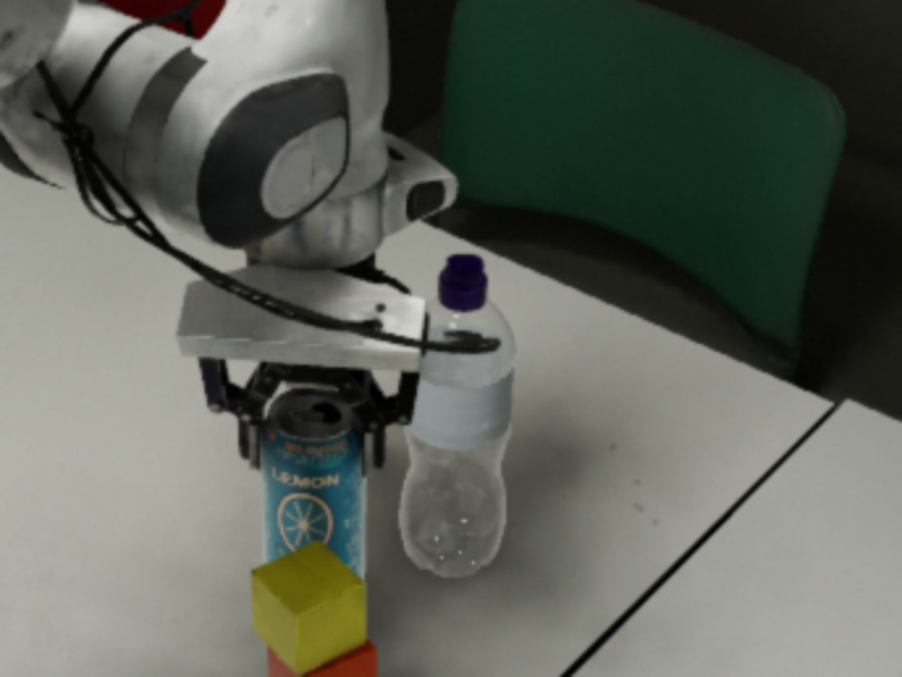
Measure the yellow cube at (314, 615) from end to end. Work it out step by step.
Physical span ≈ 6.9 cm
Edge pixels: (283, 553), (335, 657)
Apparent span = √((335 − 283)² + (657 − 553)²) = 116 px
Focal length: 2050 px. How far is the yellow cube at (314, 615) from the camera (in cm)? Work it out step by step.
Distance = focal length × physical span ÷ apparent span = 2050 × 6.9 ÷ 116 = 121.9 cm
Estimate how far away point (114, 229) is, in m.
1.754
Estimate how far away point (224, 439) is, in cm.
154.5
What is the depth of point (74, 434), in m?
1.536
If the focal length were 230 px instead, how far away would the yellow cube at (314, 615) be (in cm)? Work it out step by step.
Distance = focal length × physical span ÷ apparent span = 230 × 6.9 ÷ 116 = 13.7 cm
